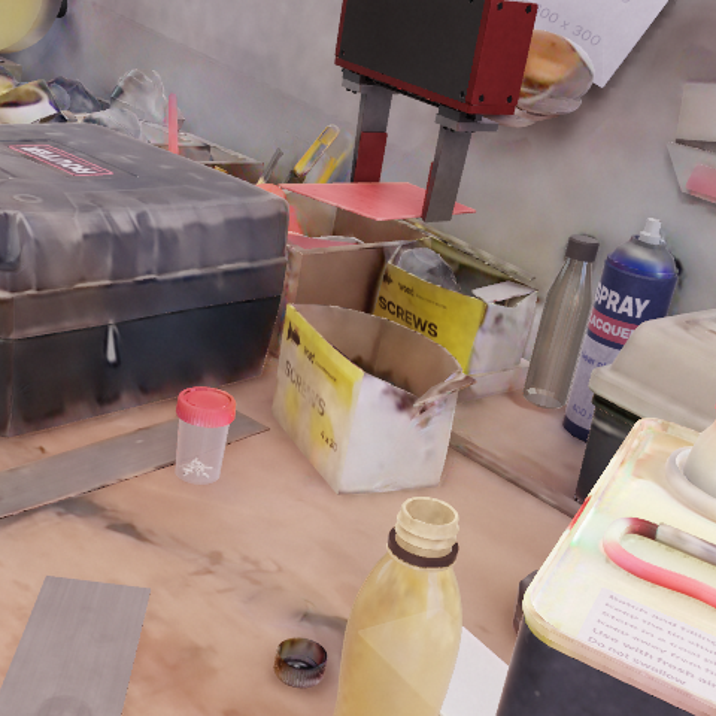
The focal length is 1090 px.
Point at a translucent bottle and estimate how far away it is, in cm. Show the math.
Location: (555, 369)
Opposite edges: (542, 408), (585, 235)
Size in the image = sqrt((585 - 542)^2 + (408 - 235)^2) = 178 px
Real size ≈ 17.2 cm
Depth = focal length * real size / size in the image = 1090 * 17.2 / 178 = 105.3 cm
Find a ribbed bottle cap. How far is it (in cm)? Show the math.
Location: (300, 658)
Opposite edges: (274, 657), (325, 667)
Size in the image = sqrt((325 - 274)^2 + (667 - 657)^2) = 52 px
Real size ≈ 2.9 cm
Depth = focal length * real size / size in the image = 1090 * 2.9 / 52 = 60.8 cm
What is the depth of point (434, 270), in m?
1.08
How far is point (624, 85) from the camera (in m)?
1.00
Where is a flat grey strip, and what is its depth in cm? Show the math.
Location: (85, 663)
Opposite edges: (20, 639), (132, 666)
Size in the image = sqrt((132 - 20)^2 + (666 - 639)^2) = 115 px
Real size ≈ 6.6 cm
Depth = focal length * real size / size in the image = 1090 * 6.6 / 115 = 62.6 cm
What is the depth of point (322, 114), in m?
1.30
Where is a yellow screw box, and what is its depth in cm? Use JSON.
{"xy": [333, 382], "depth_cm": 83.8}
